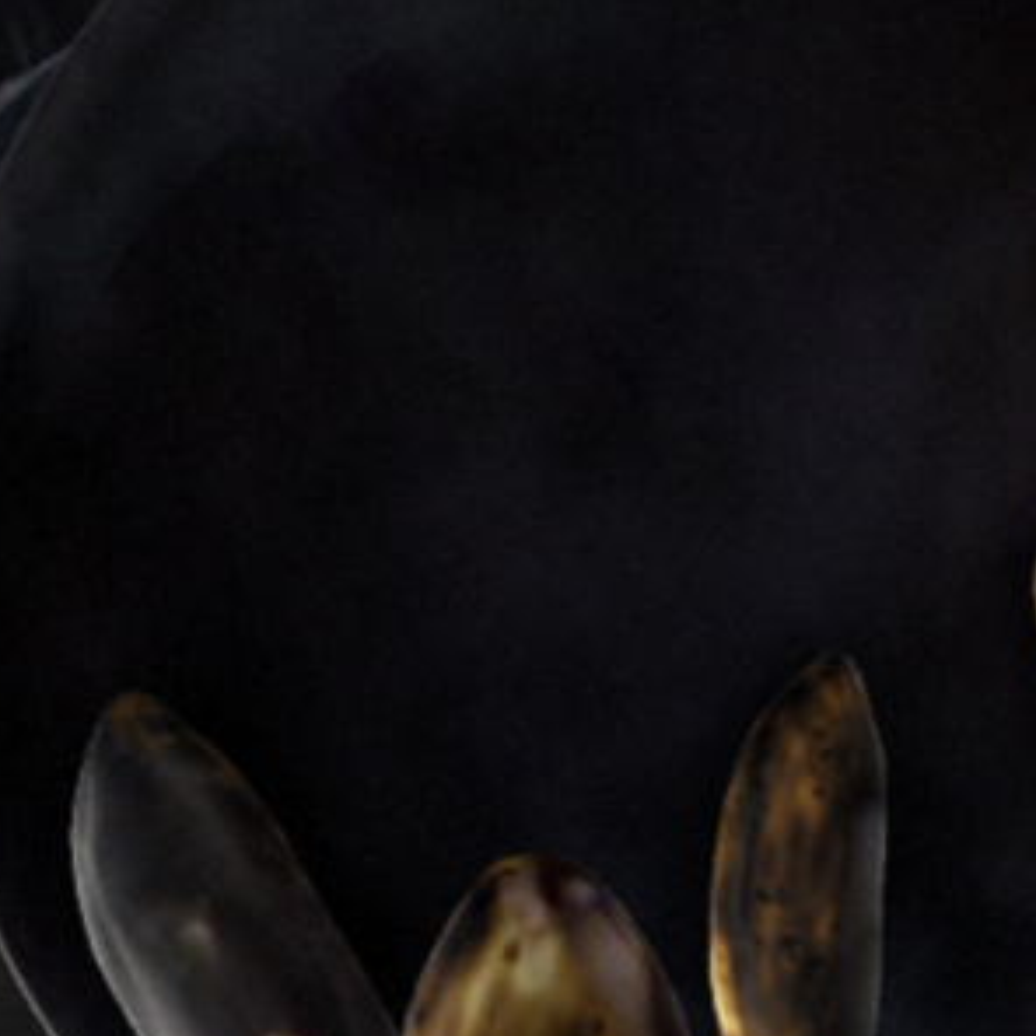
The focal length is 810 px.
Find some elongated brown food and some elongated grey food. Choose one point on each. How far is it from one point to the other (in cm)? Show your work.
Elongated brown food: pixel (813, 852), depth: about 12.7 cm
Elongated grey food: pixel (173, 897), depth: about 12.8 cm
Gap in the image plane: about 10.0 cm
Depth gap = 12.8 - 12.7 = 0.1 cm
Total distance = sqrt(gap in the image plane^2 + depth gap^2) = sqrt(10.0^2 + 0.1^2) = 10.0 cm
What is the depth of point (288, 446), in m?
0.14
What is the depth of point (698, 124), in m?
0.14
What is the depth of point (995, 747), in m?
0.15
